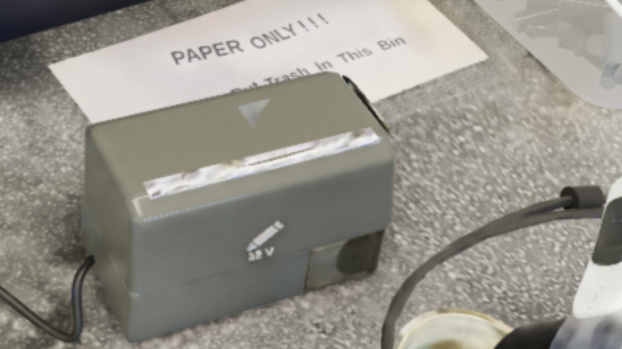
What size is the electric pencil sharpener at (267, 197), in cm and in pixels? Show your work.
True size ≈ 18.0 cm
Endpoints: (82, 240), (395, 168)
Apparent size = √((395 - 82)² + (240 - 168)²) = 321 px
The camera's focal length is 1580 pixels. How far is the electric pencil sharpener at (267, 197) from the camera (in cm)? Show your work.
Depth = focal length × true size / apparent size = 1580 × 18.0 / 321 = 88.6 cm
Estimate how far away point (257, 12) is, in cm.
108.0
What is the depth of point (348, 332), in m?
0.872
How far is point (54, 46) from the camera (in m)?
1.045
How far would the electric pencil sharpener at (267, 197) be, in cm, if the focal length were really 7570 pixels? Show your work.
Depth = focal length × true size / apparent size = 7570 × 18.0 / 321 = 424.5 cm
